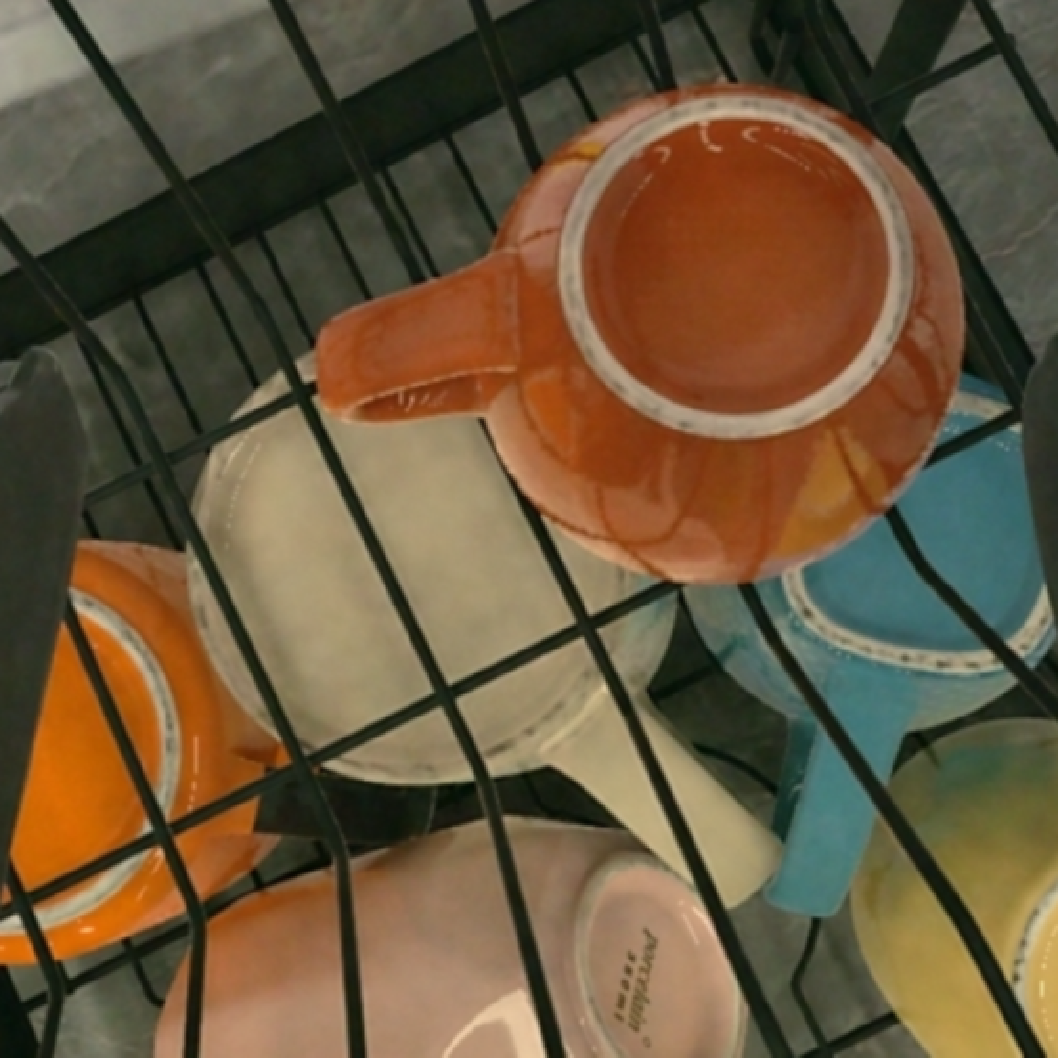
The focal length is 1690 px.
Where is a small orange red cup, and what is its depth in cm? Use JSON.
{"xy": [733, 247], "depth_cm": 18.5}
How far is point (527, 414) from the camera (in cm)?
20.5
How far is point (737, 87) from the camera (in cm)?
19.7
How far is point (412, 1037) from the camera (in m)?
0.314
